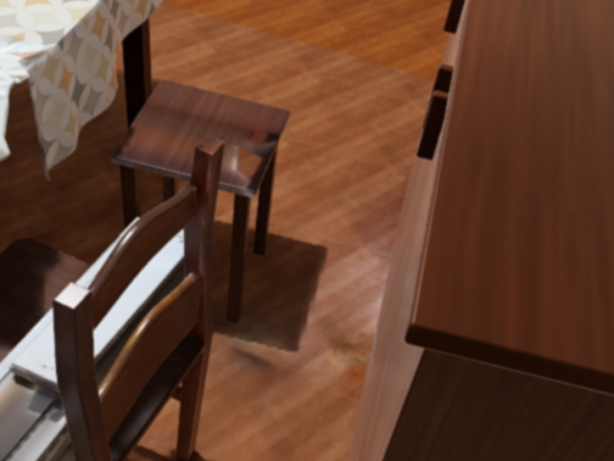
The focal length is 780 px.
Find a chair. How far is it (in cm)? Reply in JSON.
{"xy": [160, 350], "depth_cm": 125.5}
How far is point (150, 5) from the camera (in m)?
1.892
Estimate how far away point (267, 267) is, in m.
2.204
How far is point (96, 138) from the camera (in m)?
2.442
